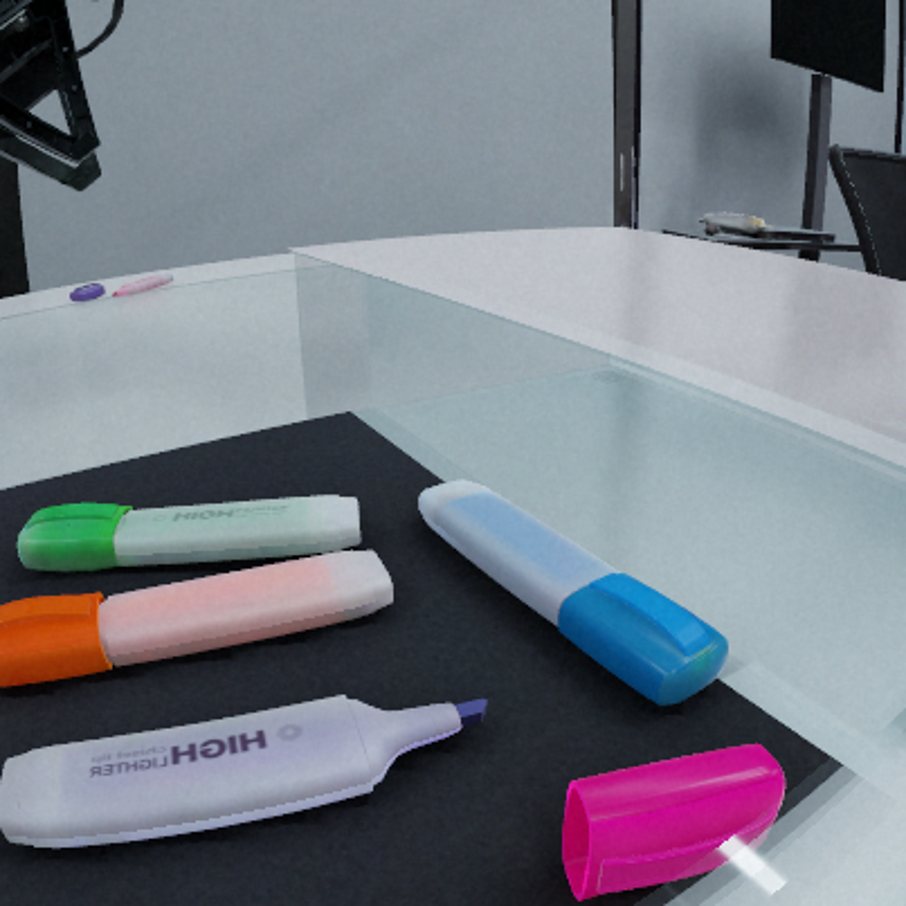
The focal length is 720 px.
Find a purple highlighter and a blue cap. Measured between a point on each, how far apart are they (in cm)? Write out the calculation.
Purple highlighter: at (203, 760), depth: about 12.3 cm
Blue cap: at (655, 630), depth: about 16.4 cm
Offset across the image: about 9.7 cm
Depth offset = 16.4 - 12.3 = 4.1 cm
Total distance = sqrt(offset across the image^2 + depth offset^2) = sqrt(9.7^2 + 4.1^2) = 10.5 cm
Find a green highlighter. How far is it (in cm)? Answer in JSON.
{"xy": [219, 529], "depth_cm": 21.0}
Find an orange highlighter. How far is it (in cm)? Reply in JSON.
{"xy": [196, 623], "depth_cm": 16.7}
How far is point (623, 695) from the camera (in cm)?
16.4
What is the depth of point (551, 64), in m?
1.57
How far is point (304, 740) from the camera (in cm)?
13.1
